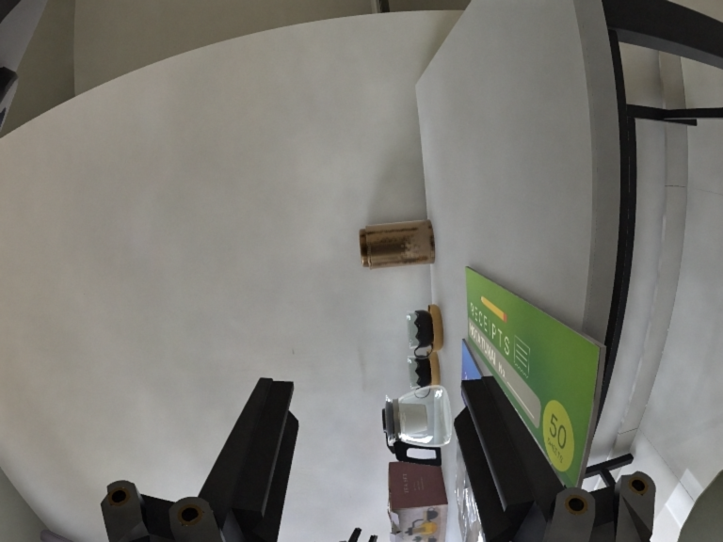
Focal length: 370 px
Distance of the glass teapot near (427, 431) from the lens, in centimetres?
About 60.4 cm.

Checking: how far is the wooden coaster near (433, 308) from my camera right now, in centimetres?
About 68.1 cm.

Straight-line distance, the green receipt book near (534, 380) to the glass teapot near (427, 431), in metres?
About 0.436 m.

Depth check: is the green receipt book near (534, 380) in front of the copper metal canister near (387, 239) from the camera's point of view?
Yep.

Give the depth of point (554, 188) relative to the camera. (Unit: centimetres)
About 18.3 cm.

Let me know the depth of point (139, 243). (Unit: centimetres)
About 79.4 cm.

